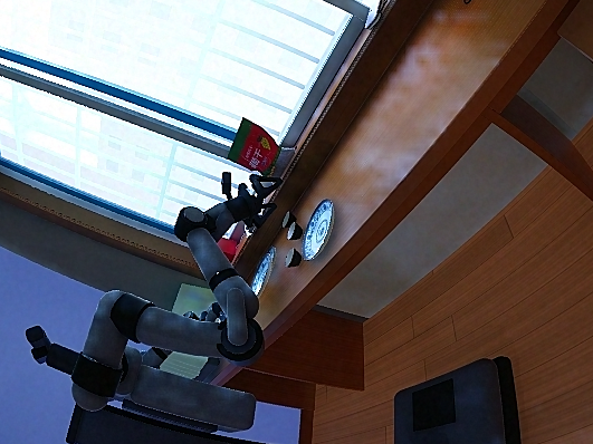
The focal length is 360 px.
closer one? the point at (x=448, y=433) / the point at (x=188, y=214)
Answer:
Looks like the point at (x=188, y=214).
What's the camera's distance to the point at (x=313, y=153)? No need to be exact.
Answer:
Around 1.18 m.
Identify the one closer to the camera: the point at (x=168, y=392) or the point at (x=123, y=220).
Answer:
Going with the point at (x=168, y=392).
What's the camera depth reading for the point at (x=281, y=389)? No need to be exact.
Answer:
Looks like 2.18 m.
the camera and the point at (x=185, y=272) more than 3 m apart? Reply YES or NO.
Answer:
NO
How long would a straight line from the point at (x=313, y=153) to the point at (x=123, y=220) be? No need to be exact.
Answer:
That's roughly 1.08 m.
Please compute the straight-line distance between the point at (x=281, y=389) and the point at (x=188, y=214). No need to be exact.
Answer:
Around 1.81 m, point to point.
